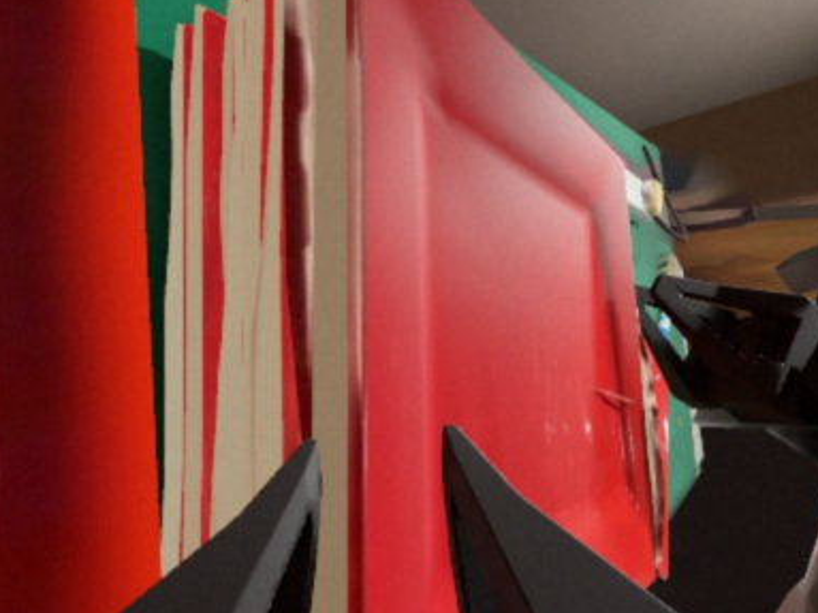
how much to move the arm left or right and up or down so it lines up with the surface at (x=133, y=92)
Roughly 0.068 m to the left and 0.074 m up.
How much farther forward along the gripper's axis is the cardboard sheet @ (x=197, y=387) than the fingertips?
0.045 m ahead.
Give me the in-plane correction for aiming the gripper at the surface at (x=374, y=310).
That's 0.001 m to the left and 0.025 m up.
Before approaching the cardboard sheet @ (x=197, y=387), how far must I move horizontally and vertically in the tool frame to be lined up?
The in-plane displacement from the gripper axis to the cardboard sheet @ (x=197, y=387) amounts to 0.060 m to the left and 0.014 m down.
